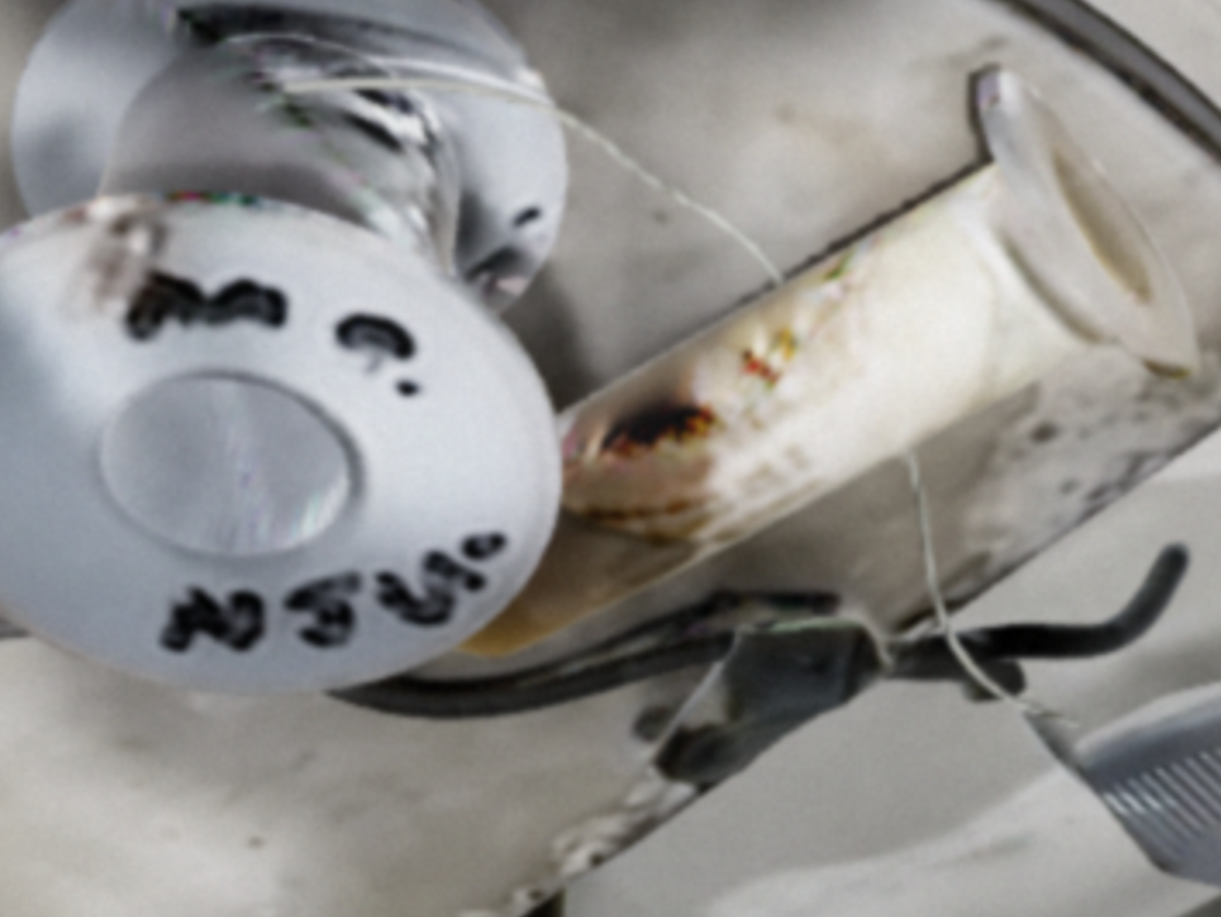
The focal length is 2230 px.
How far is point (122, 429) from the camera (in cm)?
18.0
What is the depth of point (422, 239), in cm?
18.7
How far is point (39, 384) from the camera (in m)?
0.169
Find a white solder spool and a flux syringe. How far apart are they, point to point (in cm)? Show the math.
White solder spool: pixel (284, 105), depth ≈ 18.6 cm
Flux syringe: pixel (705, 487), depth ≈ 20.5 cm
Difference across the image ≈ 4.9 cm
Depth difference = 20.5 − 18.6 = 1.9 cm
Distance = √(difference across the image² + depth difference²) = √(4.9² + 1.9²) = 5.3 cm
